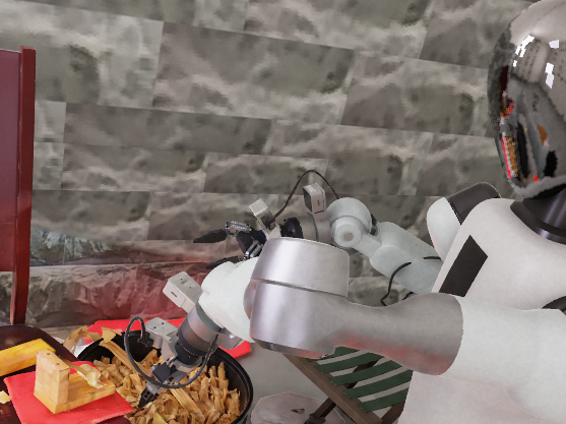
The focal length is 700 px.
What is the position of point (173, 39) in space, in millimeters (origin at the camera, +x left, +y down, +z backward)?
(280, -437, -1813)

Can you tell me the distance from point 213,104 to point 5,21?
563 mm

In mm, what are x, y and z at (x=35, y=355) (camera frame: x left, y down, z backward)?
(407, 235, -1130)

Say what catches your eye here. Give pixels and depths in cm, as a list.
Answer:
- small wooden stand (51, 381): 101.4 cm

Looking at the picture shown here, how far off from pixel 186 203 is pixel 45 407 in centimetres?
102.7

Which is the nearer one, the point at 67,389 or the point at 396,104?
the point at 67,389

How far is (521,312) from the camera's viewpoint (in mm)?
746

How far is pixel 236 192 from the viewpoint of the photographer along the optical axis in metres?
2.07

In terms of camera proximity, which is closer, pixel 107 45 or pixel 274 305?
pixel 274 305

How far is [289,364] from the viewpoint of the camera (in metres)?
2.07

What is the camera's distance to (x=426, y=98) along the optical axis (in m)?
2.27

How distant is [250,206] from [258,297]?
2.024 ft

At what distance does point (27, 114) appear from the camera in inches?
45.20

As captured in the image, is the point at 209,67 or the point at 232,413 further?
the point at 209,67

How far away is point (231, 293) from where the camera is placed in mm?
828

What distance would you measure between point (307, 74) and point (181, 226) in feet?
1.85

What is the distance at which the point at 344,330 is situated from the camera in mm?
663

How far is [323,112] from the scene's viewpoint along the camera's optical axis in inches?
83.22
